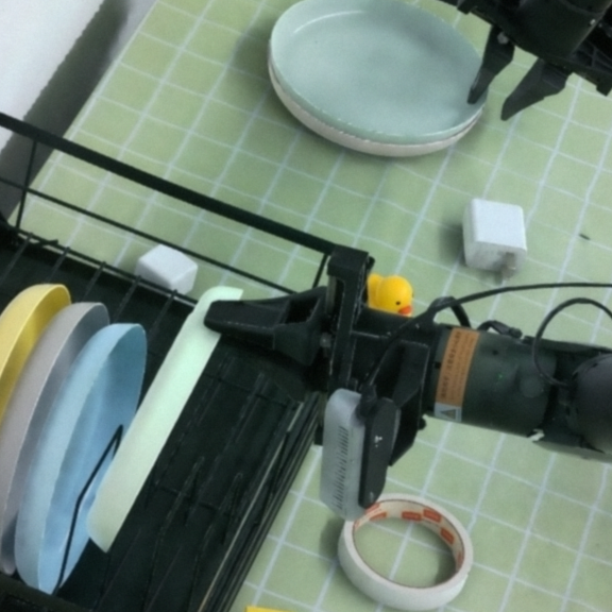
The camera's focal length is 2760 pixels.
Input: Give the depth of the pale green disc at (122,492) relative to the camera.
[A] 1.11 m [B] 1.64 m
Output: [B] 1.64 m
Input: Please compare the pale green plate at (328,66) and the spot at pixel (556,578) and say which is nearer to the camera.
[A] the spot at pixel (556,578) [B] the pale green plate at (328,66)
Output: [A] the spot at pixel (556,578)
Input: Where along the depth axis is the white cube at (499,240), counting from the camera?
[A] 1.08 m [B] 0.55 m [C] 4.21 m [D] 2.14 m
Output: [D] 2.14 m
